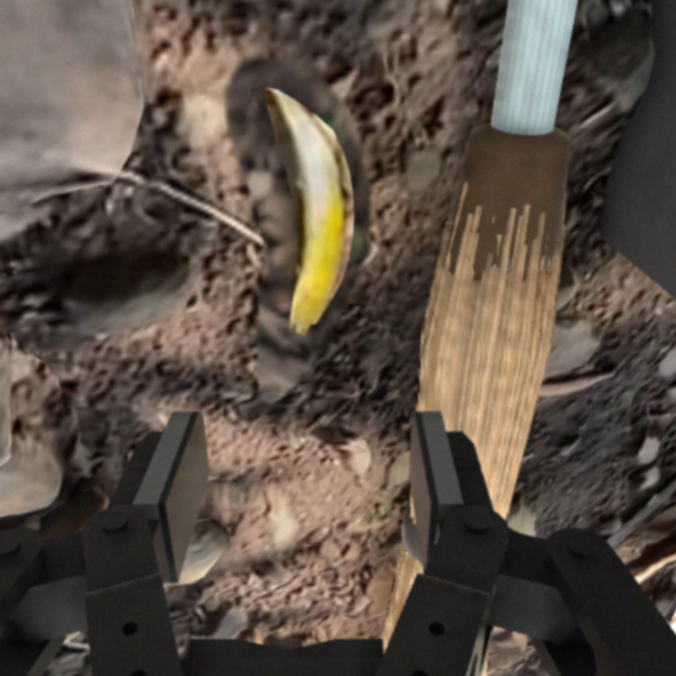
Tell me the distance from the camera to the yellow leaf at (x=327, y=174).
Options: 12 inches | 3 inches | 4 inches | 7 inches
12 inches

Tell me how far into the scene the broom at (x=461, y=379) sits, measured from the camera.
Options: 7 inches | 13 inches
13 inches

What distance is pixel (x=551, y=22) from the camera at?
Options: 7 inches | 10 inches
10 inches

